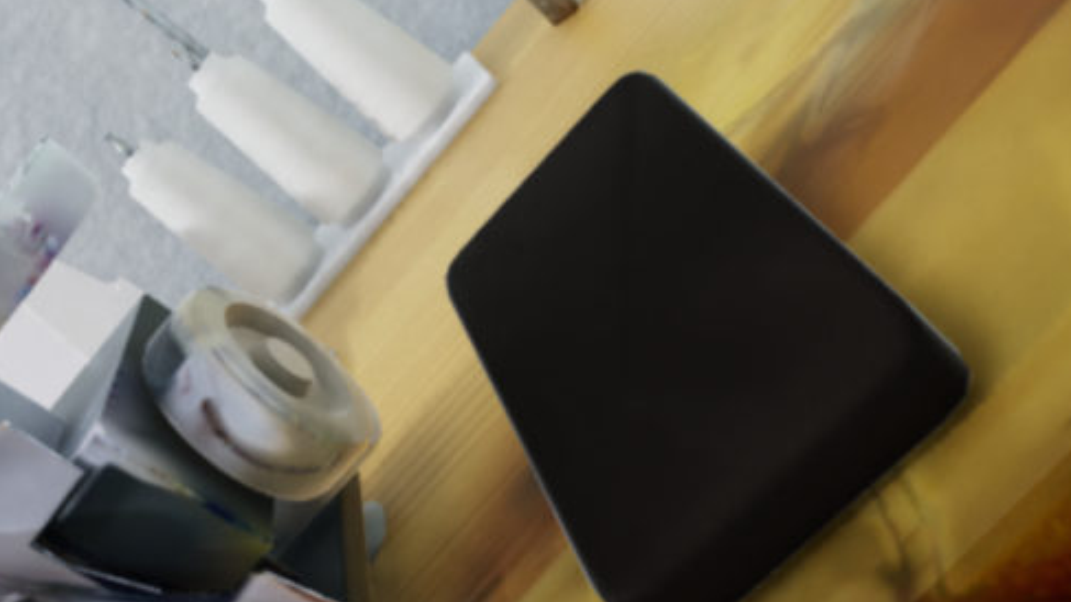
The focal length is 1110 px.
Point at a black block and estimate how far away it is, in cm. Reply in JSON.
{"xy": [784, 370], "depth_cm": 21.0}
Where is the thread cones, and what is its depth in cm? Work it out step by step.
Position in the image: (366, 53)
Edge pixels: (327, 79), (386, 18)
Size in pixels = sqrt((386 - 327)**2 + (79 - 18)**2) = 85 px
True size ~ 4.4 cm
Distance from the camera = focal length * true size / size in pixels = 1110 * 4.4 / 85 = 57.5 cm
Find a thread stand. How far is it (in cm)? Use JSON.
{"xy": [412, 172], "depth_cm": 58.2}
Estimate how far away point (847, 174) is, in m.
0.276
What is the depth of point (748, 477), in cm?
20.5
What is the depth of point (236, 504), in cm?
24.5
